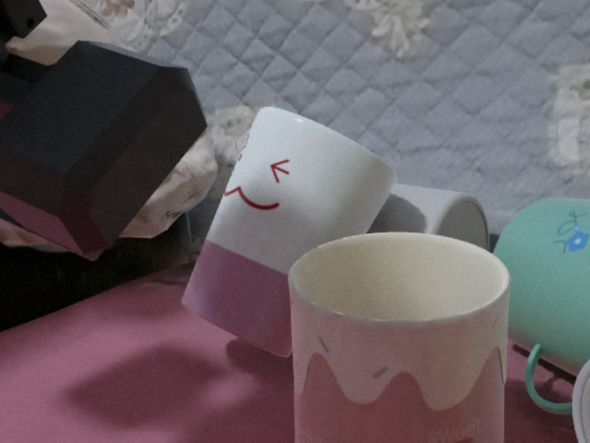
Prompt: Which of the two, the white pink face mug at x=273, y=221 or pixel x=353, y=410, is further from the camera?
Response: white pink face mug at x=273, y=221

Prompt: Guess how far pixel x=460, y=263 is from the lens. Report lengths in centimeters.
Response: 34.3

Prompt: Check whether pixel x=3, y=234 lies at a greater depth than pixel x=527, y=223.
Response: yes

Prompt: Is pixel x=280, y=228 located more distant from the camera compared to pixel x=164, y=127?
Response: yes

Prompt: I'm wondering how far pixel x=82, y=162 is from the white pink face mug at x=273, y=221. Report lengths in centimeters.
Response: 17.9

Prompt: How far back from the lens is pixel x=82, y=162? Report lengths in centimeters.
Response: 23.1

